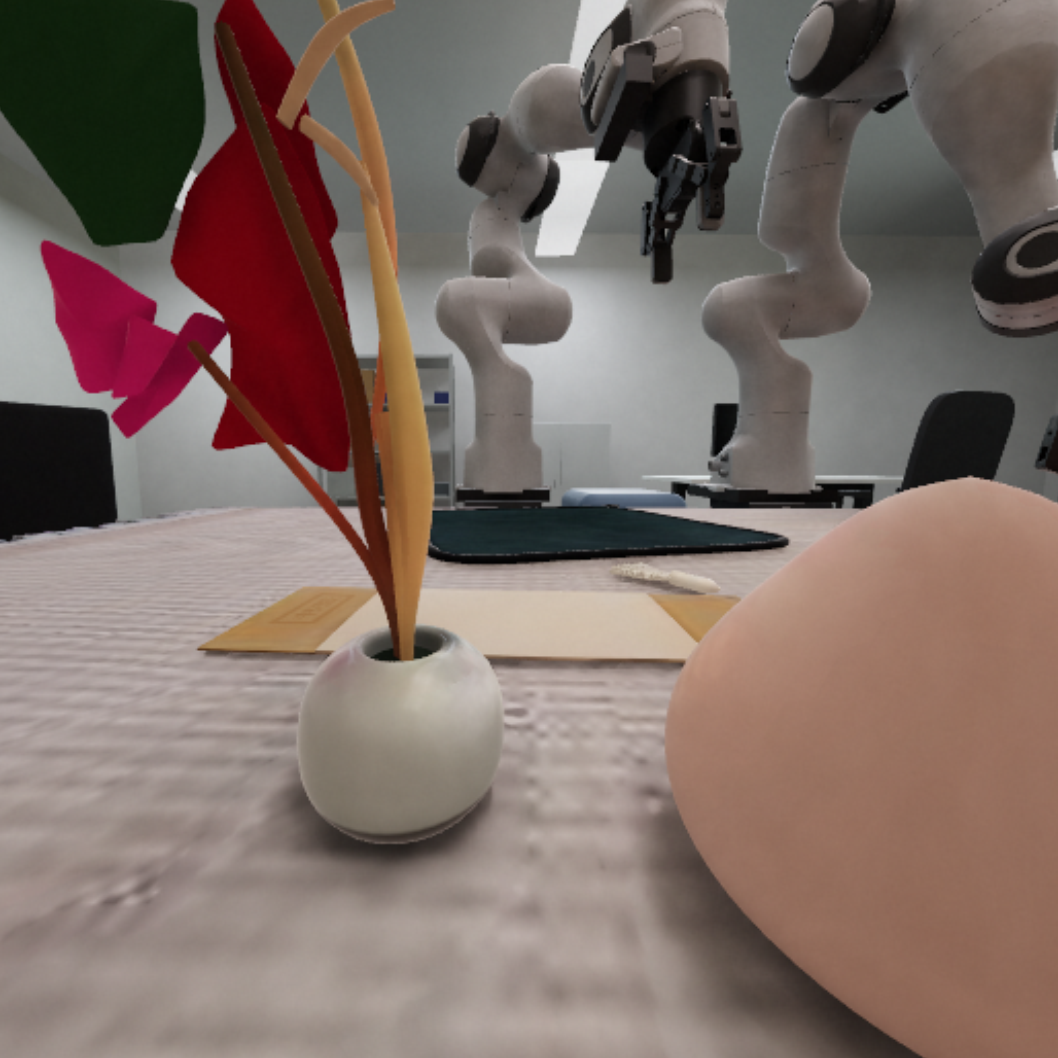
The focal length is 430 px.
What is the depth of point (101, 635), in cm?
16.2
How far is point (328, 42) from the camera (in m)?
0.058
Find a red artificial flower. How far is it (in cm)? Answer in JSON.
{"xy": [276, 260], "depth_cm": 7.1}
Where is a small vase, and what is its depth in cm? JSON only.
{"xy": [394, 739], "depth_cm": 6.7}
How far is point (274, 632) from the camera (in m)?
0.158
